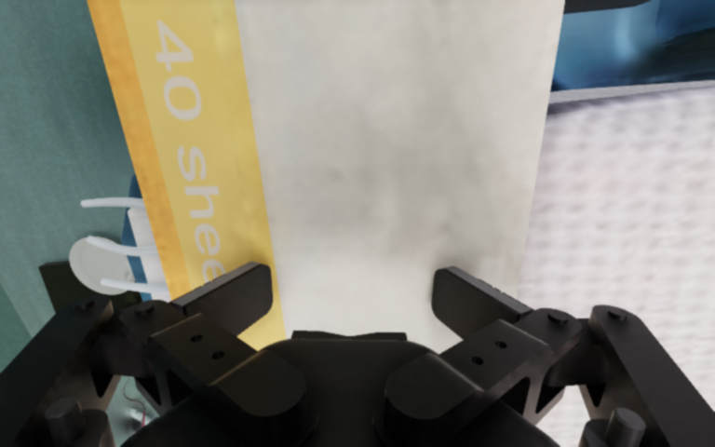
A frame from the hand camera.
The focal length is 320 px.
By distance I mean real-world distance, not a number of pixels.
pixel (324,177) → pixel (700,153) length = 14.0 centimetres.
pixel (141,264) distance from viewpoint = 14.4 centimetres.
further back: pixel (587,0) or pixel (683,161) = Pixel (587,0).
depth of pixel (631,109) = 12.0 centimetres.
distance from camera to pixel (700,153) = 12.1 centimetres.
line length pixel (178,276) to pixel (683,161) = 20.4 centimetres.
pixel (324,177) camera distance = 11.9 centimetres.
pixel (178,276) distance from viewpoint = 13.6 centimetres.
